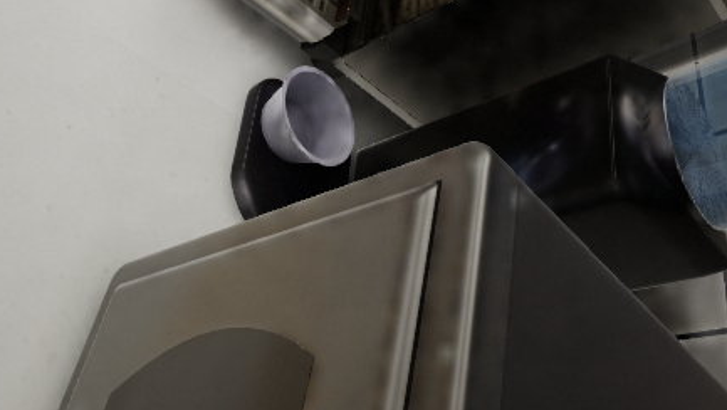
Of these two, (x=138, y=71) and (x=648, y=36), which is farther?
(x=648, y=36)

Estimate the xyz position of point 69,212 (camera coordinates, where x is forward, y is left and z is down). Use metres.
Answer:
(0.464, 0.170, 0.004)

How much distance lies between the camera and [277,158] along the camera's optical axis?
58.5 centimetres

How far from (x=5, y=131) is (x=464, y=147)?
27.5cm

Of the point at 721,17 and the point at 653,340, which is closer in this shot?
the point at 653,340

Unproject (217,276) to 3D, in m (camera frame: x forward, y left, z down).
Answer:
(0.369, 0.067, 0.033)

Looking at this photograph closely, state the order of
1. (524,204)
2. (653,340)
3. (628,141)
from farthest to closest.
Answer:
(628,141)
(653,340)
(524,204)

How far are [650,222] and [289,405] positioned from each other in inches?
12.34

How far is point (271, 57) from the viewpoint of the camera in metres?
0.630

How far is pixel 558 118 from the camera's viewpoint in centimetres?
54.0

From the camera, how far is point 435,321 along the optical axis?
270 mm

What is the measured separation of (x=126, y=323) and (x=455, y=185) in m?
0.196

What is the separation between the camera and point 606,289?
35.1cm

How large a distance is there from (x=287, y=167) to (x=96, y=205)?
15.6cm

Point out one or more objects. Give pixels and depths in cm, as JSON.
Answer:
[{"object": "bowl", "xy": [291, 120], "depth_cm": 60.5}]

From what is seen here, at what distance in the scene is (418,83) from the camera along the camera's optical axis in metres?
0.663

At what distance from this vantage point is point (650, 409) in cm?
35.4

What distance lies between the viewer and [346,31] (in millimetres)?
662
